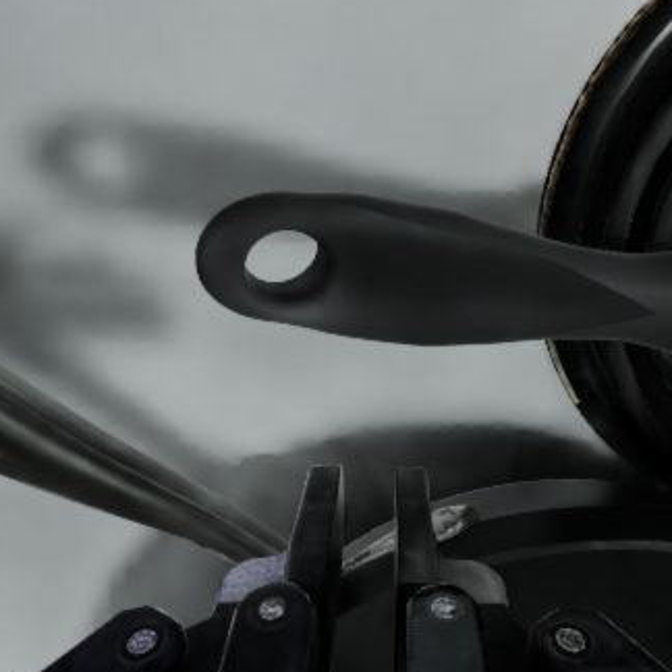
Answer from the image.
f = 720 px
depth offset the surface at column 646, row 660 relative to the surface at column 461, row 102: -0.109 meters
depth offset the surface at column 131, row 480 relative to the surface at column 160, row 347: -0.080 meters
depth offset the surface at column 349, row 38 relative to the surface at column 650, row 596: -0.080 meters
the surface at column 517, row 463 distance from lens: 0.280 meters
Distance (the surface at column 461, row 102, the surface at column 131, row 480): 0.142 meters
